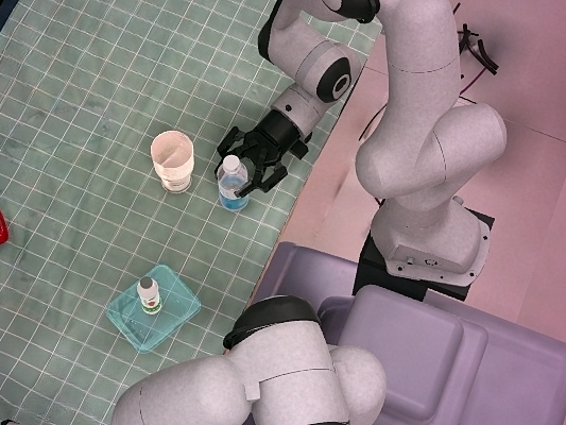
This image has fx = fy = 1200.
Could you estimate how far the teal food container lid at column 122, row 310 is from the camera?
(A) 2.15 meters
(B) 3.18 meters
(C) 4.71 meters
(A) 2.15 meters
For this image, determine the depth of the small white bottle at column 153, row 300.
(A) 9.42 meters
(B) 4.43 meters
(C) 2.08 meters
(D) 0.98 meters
(C) 2.08 meters
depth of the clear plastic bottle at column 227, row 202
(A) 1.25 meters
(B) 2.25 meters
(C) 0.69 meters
(B) 2.25 meters
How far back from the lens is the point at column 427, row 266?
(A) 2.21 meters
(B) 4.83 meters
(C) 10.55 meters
(A) 2.21 meters
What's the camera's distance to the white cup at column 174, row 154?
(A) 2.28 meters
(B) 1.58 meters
(A) 2.28 meters
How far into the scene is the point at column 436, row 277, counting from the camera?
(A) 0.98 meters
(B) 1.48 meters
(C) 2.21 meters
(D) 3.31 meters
(C) 2.21 meters
